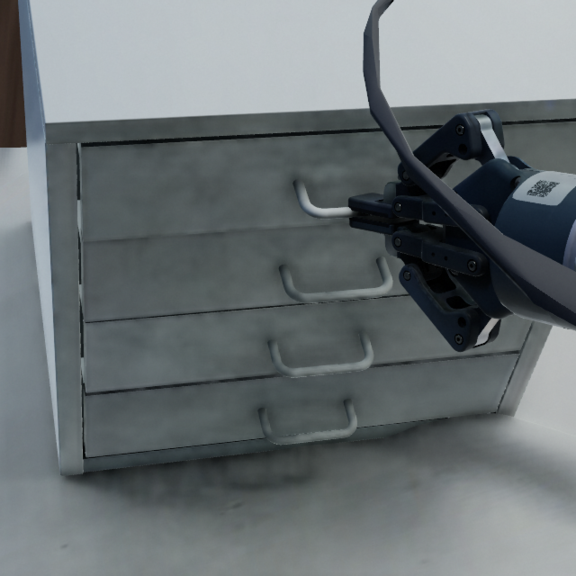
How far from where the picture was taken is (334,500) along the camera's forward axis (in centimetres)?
94.6

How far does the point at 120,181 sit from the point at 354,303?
204 mm

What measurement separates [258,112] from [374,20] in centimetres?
41.1

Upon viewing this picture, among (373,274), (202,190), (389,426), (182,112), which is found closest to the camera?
(182,112)

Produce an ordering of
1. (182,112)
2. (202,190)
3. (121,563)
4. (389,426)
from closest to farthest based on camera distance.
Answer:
(182,112)
(202,190)
(121,563)
(389,426)

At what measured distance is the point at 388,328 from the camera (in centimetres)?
87.8

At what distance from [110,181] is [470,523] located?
405 millimetres

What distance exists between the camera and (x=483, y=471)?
97.5cm

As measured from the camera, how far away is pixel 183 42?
28.63 inches

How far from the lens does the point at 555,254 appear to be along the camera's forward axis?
594mm

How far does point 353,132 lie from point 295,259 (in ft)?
0.358

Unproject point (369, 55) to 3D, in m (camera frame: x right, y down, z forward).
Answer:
(0.017, -0.048, 0.266)

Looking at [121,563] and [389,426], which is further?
[389,426]

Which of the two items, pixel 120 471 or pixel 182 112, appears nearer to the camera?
pixel 182 112

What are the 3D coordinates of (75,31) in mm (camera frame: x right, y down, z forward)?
(-120, -145, 723)

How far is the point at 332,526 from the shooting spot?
3.055ft

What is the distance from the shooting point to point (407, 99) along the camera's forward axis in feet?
2.356

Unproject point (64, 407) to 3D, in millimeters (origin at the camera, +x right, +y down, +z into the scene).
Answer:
(-152, 81, 867)

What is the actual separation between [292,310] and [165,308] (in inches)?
3.39

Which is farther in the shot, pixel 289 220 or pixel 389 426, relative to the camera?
pixel 389 426

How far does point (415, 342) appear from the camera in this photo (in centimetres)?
89.8

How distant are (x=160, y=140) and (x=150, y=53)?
54mm

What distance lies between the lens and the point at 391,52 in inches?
29.29
